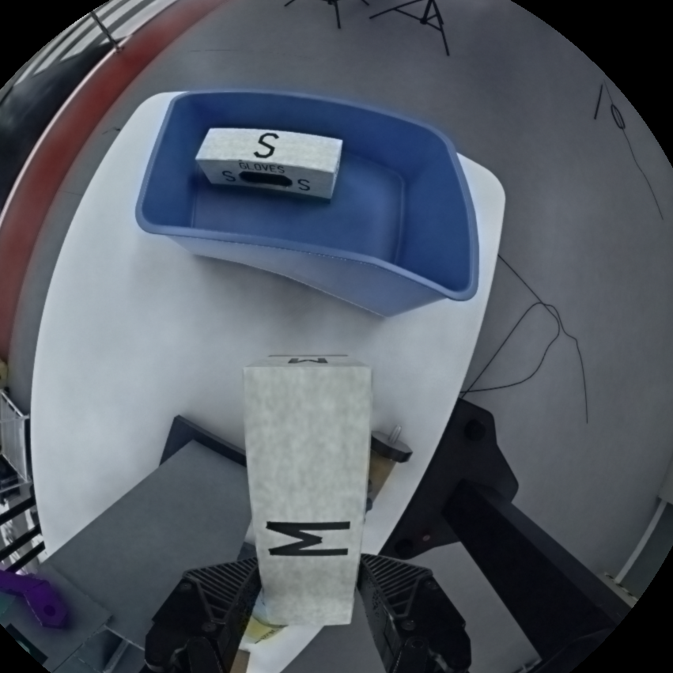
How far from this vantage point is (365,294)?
0.252m

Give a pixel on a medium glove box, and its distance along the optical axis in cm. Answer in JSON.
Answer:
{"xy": [286, 464], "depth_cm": 9.0}

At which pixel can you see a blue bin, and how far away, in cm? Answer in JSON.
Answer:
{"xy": [414, 209], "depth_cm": 28.1}

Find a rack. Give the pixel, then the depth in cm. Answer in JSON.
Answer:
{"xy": [8, 420], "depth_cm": 74.1}

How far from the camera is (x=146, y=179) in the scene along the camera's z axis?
17.7 centimetres

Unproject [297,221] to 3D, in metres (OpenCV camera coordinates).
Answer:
(-0.040, -0.126, 0.290)

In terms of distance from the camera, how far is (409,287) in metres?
0.210

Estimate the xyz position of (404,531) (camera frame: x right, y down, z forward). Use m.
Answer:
(0.247, 0.650, 0.774)

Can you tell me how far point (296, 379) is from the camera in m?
0.090

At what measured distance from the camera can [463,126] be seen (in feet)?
3.760

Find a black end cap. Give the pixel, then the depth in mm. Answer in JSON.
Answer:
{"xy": [384, 444], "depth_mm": 253}

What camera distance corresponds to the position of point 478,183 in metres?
0.315

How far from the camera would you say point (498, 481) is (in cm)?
80.4

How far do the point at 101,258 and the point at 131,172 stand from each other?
0.441 ft

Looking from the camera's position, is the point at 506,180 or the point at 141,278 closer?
the point at 141,278

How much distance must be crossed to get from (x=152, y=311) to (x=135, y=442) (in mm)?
169

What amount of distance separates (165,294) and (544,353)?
151.7 centimetres

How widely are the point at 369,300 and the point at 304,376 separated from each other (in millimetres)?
182

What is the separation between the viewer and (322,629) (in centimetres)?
105.1

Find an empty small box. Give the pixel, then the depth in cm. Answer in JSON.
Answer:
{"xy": [289, 167], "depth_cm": 22.8}

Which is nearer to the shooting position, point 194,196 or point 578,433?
point 194,196

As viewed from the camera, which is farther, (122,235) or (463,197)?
(122,235)
